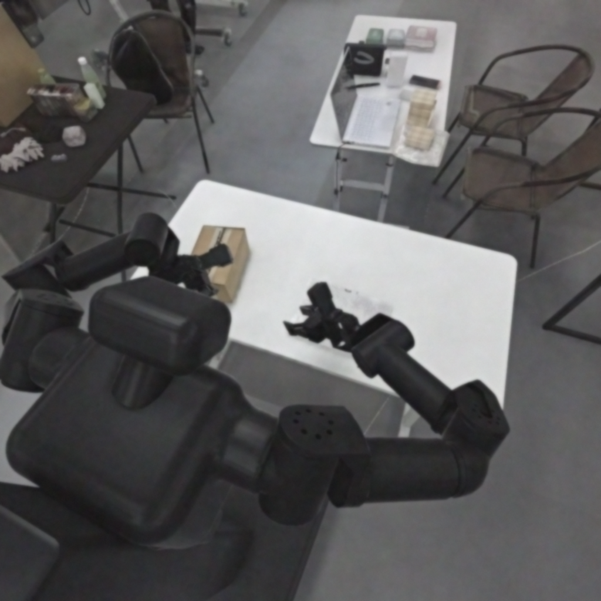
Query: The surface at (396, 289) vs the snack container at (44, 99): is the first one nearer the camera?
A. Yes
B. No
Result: A
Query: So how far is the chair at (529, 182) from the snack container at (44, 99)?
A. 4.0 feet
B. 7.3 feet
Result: B
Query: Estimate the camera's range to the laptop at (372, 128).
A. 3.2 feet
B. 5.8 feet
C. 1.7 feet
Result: B
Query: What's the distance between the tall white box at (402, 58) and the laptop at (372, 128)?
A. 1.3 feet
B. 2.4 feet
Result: A
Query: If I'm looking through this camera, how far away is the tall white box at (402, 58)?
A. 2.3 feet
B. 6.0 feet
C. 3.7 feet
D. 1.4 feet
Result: B
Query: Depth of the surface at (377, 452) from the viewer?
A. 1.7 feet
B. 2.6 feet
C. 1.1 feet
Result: A
